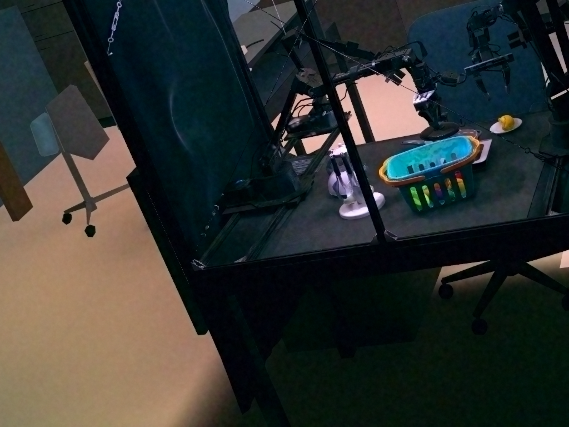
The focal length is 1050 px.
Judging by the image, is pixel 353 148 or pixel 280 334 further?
pixel 280 334

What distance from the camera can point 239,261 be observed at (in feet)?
9.889

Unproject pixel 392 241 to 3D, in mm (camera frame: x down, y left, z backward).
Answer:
(73, -285, -2786)

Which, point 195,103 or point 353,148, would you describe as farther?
point 195,103

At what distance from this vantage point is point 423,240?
2764 millimetres

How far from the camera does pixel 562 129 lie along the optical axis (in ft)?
9.472

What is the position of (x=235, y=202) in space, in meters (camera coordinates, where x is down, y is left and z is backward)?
(-0.037, 0.157, -3.389)

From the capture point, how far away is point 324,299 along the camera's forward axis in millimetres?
3751

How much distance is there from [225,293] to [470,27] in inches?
42.41

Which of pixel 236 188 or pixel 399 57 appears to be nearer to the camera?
pixel 399 57

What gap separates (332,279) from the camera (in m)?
2.945

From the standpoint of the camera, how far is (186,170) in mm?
3169

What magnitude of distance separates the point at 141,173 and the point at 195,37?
1.951 feet

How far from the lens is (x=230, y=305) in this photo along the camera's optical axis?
3.105 metres

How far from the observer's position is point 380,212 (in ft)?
9.915

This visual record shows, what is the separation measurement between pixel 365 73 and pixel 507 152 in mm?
476

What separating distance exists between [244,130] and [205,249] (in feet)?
1.644
